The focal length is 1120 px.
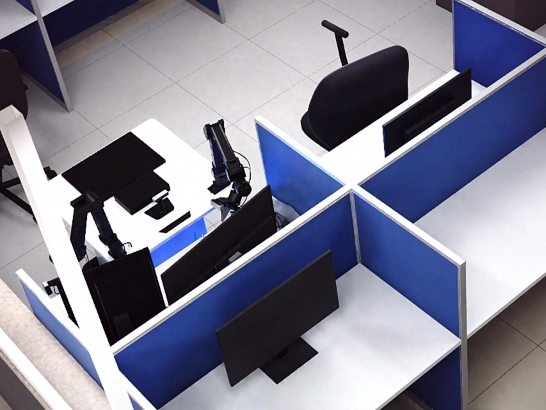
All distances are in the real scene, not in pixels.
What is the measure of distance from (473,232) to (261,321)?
116.1cm

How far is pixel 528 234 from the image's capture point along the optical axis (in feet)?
15.786

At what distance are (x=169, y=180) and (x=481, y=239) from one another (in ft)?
4.972

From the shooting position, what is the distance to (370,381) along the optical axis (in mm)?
4371

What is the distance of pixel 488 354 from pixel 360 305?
0.966 metres

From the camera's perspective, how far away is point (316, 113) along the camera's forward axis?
18.114 ft

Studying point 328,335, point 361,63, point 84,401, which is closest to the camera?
point 84,401

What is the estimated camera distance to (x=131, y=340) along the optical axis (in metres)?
4.099

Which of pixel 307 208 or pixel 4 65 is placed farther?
pixel 4 65

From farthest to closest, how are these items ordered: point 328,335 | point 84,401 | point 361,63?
point 361,63 > point 328,335 > point 84,401

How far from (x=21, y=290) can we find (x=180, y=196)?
1271 mm

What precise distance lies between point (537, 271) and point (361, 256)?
0.738 meters

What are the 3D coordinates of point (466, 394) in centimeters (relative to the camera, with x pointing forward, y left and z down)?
(473.8, -82.6, 80.6)

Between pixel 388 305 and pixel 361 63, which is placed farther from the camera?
pixel 361 63

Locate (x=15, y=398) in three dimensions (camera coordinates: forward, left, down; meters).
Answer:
(5.084, 1.168, 0.876)

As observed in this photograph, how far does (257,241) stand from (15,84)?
1.977 m

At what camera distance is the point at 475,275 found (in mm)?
4687

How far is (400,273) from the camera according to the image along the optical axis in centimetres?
457.5

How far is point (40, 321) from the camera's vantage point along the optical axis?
4556 millimetres

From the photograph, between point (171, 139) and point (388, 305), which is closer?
point (388, 305)

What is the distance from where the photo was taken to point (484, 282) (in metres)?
4.653

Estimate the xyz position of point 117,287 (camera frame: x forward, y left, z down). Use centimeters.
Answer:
(418.2, 58.2, 30.8)

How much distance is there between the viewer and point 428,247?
426.6cm
